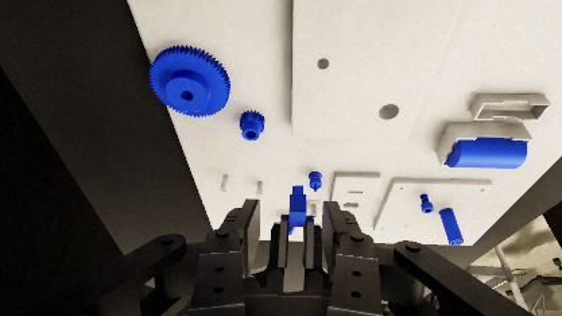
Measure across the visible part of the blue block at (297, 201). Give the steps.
Real size ~ 3.1 cm
Edge pixels: (297, 185), (297, 226)
Size in pixels = 226 - 185 = 41 px
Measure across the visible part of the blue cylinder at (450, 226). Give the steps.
Real size ~ 4.5 cm
Edge pixels: (444, 207), (457, 245)
Size in pixels = sqrt((457 - 444)**2 + (245 - 207)**2) = 40 px
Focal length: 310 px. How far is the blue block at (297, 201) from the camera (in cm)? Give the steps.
Distance = focal length * real size / size in pixels = 310 * 3.1 / 41 = 23.4 cm
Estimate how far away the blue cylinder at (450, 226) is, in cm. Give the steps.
Distance = focal length * real size / size in pixels = 310 * 4.5 / 40 = 34.9 cm
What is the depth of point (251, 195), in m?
0.38
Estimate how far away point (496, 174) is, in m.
0.34
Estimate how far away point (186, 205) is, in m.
0.42
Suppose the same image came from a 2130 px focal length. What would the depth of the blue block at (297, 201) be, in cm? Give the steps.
Distance = focal length * real size / size in pixels = 2130 * 3.1 / 41 = 161.0 cm
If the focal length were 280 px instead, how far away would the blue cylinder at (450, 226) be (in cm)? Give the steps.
Distance = focal length * real size / size in pixels = 280 * 4.5 / 40 = 31.5 cm
